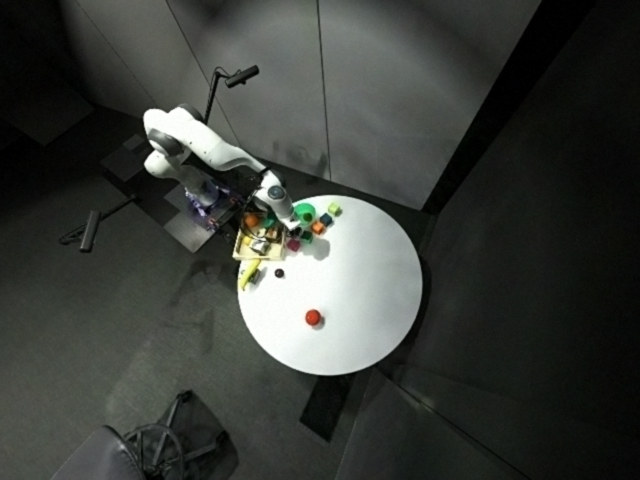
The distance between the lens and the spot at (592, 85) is 0.572 metres.
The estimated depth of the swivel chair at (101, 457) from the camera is 1.011 metres.
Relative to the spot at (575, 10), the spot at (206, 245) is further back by 1.360 metres.
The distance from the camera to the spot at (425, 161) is 1.630 metres.
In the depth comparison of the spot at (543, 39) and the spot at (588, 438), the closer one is the spot at (588, 438).
